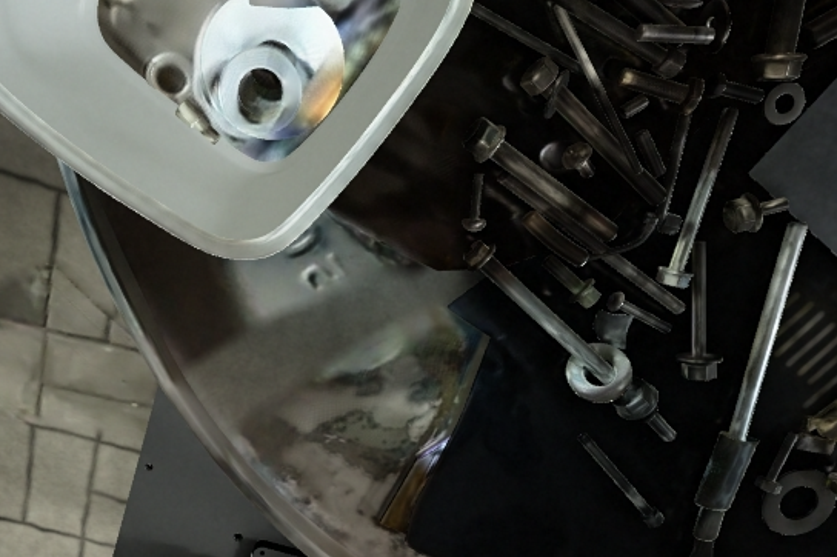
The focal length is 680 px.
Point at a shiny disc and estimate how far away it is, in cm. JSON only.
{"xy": [316, 62], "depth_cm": 20.8}
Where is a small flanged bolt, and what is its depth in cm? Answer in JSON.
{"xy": [585, 293], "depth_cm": 23.0}
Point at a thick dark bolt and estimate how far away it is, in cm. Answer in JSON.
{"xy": [665, 91], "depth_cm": 21.3}
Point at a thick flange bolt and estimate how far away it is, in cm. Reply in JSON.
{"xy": [483, 136], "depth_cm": 21.2}
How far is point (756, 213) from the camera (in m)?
0.221
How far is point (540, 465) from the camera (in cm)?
26.1
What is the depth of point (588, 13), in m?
0.204
